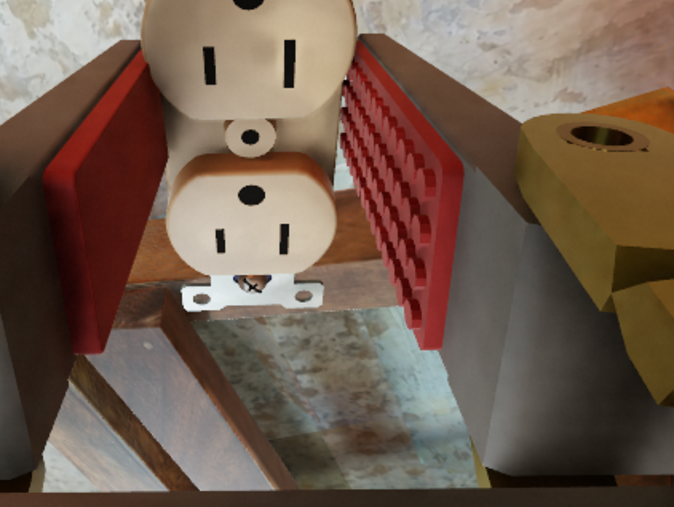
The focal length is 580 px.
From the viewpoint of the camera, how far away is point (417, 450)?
1.883ft

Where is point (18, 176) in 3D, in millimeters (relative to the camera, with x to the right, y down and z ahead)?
(-28, -7, 46)

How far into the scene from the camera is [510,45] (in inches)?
11.79

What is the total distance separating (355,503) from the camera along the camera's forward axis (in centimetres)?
2.4

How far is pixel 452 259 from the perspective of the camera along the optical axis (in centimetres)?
5.9

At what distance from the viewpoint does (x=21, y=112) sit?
6.0 cm

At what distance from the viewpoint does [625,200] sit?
0.120 feet

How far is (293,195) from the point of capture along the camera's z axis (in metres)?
0.108

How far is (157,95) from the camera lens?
9.2 centimetres

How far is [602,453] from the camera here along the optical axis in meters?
0.055
